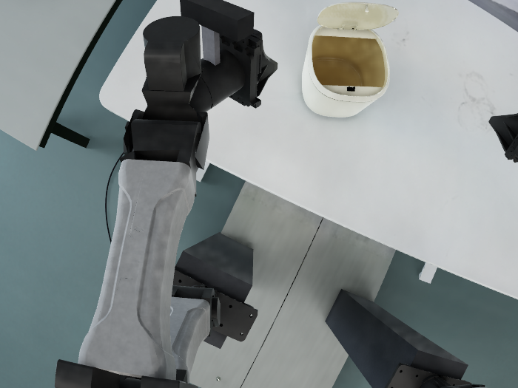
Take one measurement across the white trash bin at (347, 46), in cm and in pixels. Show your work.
Physical size ≈ 13.8 cm
Opposite edges: (306, 53), (389, 64)
Size in pixels = √((389 − 306)² + (64 − 53)²) = 84 px
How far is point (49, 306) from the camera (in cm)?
118.9
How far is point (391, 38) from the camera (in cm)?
75.1
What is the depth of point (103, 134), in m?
1.353
